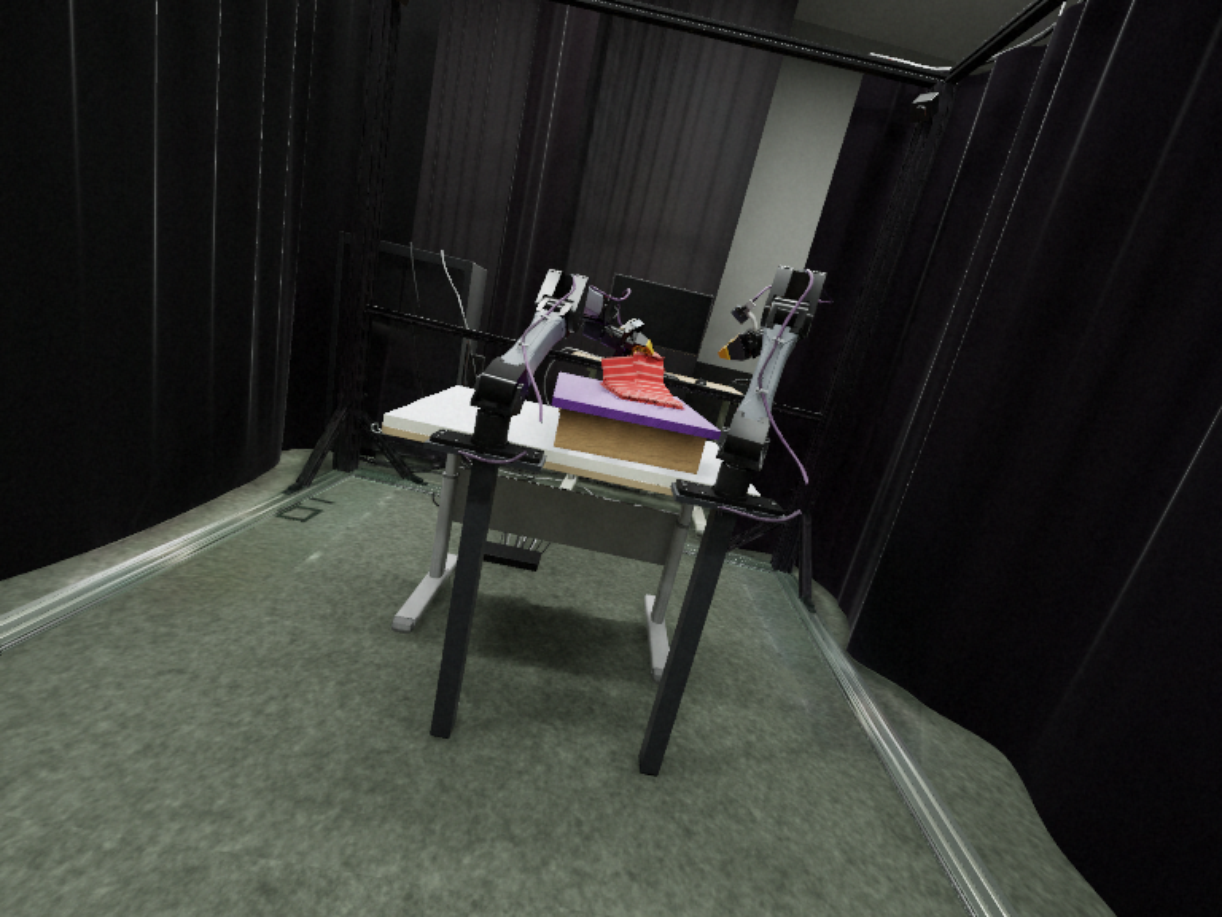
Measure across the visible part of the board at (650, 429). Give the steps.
Physical size ≈ 32.3 cm
Edge pixels: (558, 409), (706, 441)
Size in pixels = √((706 - 558)² + (441 - 409)²) = 151 px
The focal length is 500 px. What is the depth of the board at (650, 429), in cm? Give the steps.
Distance = focal length × physical size / size in pixels = 500 × 32.3 / 151 = 107.0 cm
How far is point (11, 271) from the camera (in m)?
1.104
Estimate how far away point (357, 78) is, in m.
2.112
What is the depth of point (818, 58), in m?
1.803
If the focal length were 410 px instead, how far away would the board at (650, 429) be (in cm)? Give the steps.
Distance = focal length × physical size / size in pixels = 410 × 32.3 / 151 = 87.7 cm
